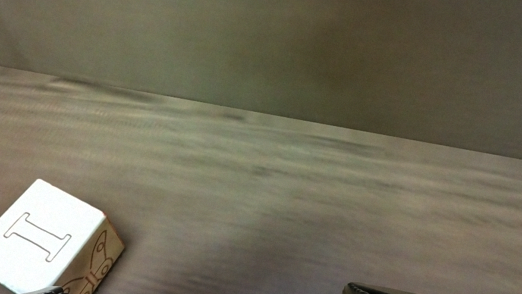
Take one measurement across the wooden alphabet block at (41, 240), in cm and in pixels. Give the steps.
Real size ≈ 3.9 cm
Edge pixels: (3, 214), (99, 282)
Apparent size = √((99 − 3)² + (282 − 214)²) = 118 px
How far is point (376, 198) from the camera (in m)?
0.151
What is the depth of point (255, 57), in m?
0.156
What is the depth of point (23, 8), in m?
0.166
